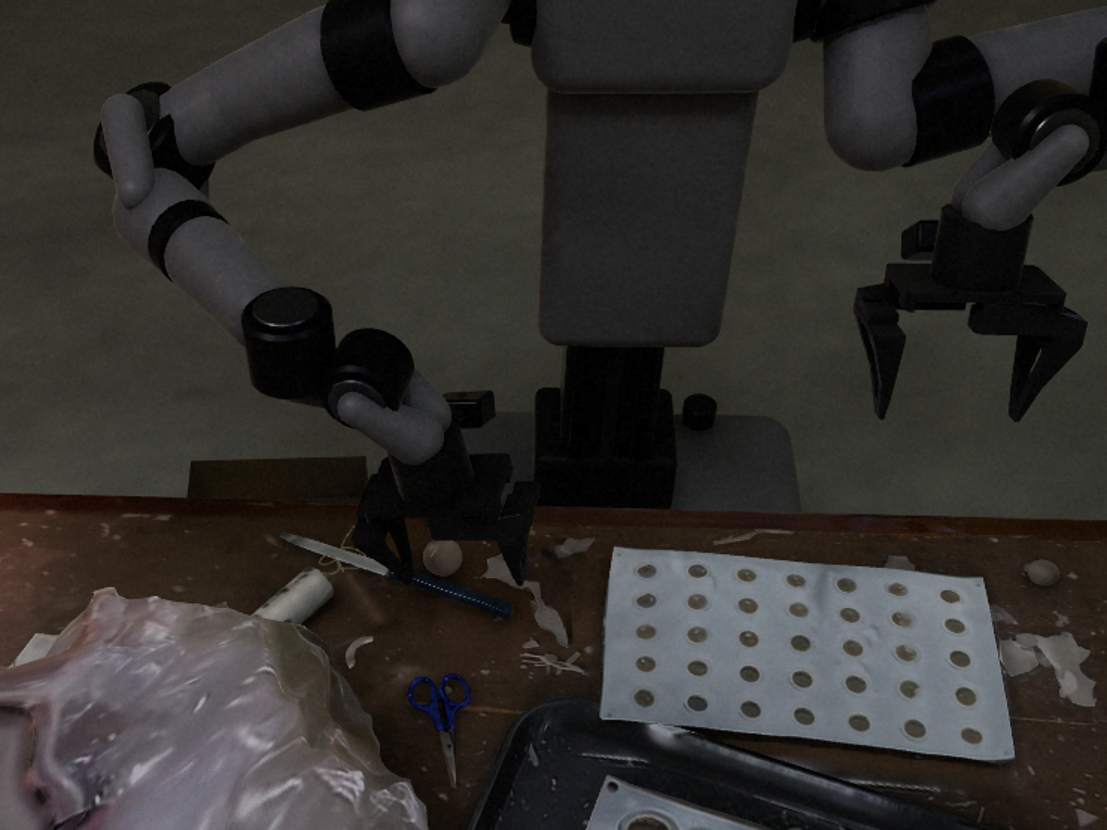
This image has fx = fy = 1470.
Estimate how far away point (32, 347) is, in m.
2.300
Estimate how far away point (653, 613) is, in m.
1.239
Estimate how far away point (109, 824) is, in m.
0.968
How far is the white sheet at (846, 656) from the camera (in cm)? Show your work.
True size ≈ 31.7 cm
Endpoints: (602, 633), (1001, 671)
Apparent size = sqrt((1001 - 602)^2 + (671 - 633)^2) = 401 px
Distance = focal length * true size / apparent size = 1470 * 31.7 / 401 = 116.2 cm
